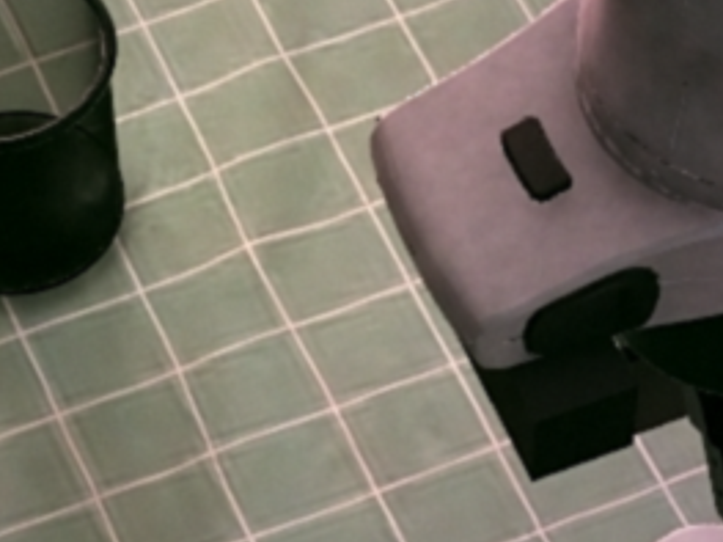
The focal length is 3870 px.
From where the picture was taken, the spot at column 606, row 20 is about 33 in away.
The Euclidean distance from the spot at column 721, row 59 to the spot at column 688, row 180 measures 2 in.
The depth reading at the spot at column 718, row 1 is 31 in.
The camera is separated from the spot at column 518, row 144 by 34 in.
